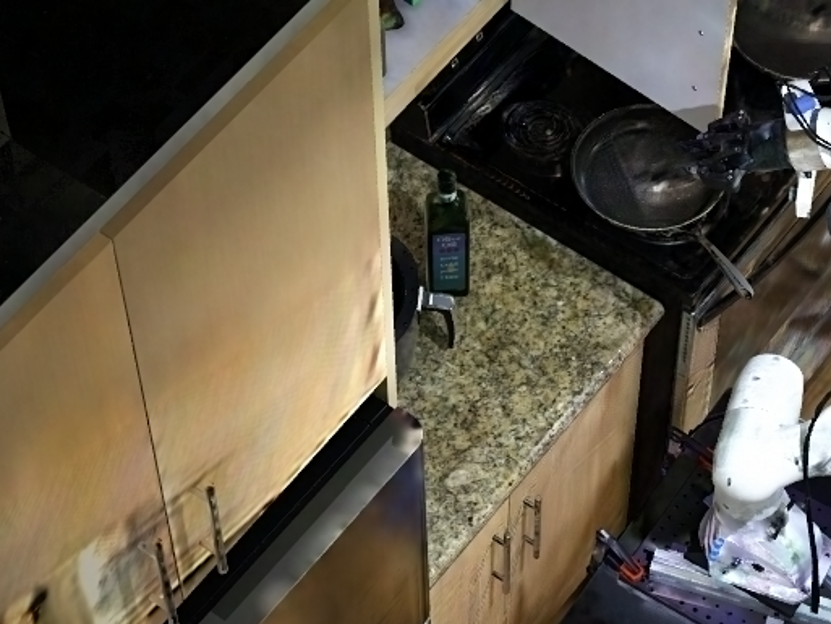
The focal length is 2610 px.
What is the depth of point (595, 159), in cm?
462.8
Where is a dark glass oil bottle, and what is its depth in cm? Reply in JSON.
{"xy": [441, 221], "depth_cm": 436.8}
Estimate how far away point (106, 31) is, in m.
3.268
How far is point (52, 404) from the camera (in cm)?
269.8
